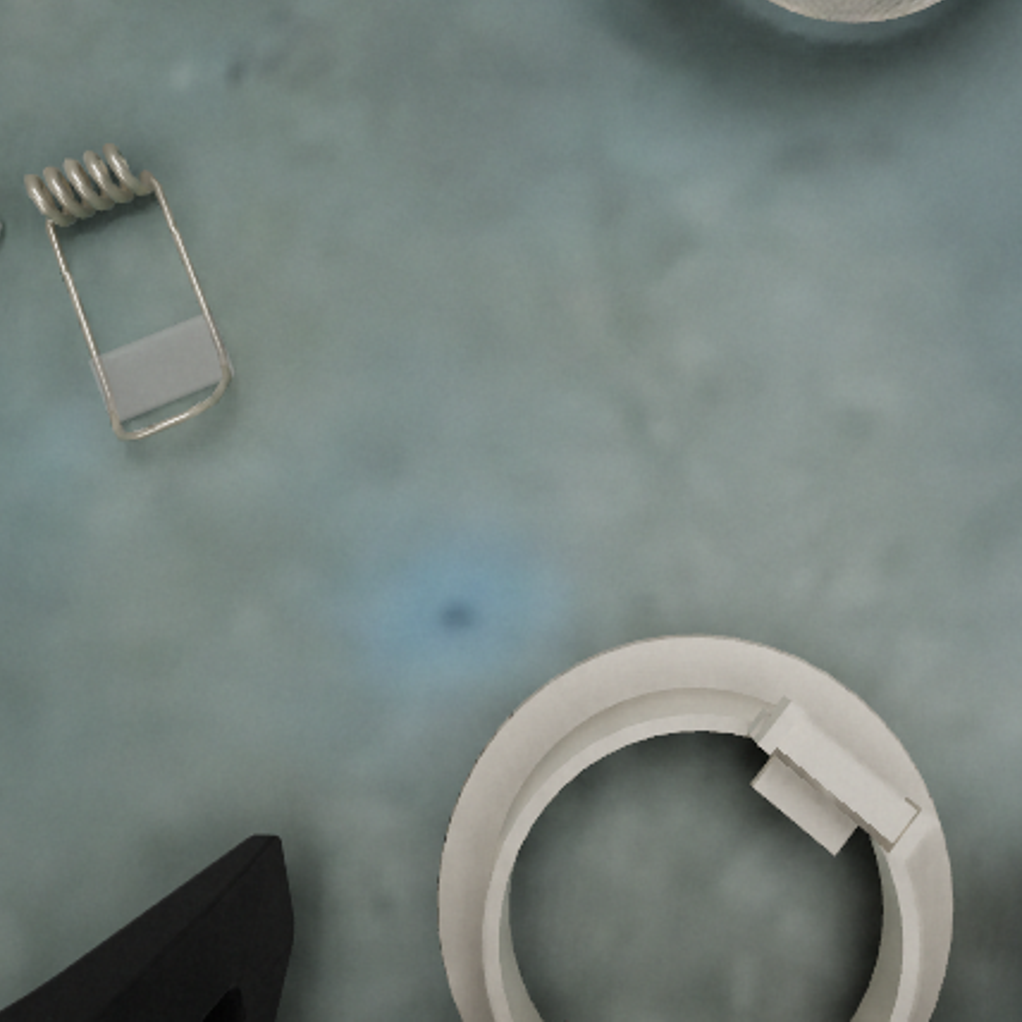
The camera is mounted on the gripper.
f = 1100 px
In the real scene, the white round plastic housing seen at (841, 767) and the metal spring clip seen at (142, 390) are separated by ten centimetres, point to point.
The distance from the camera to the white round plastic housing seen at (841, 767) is eleven centimetres.
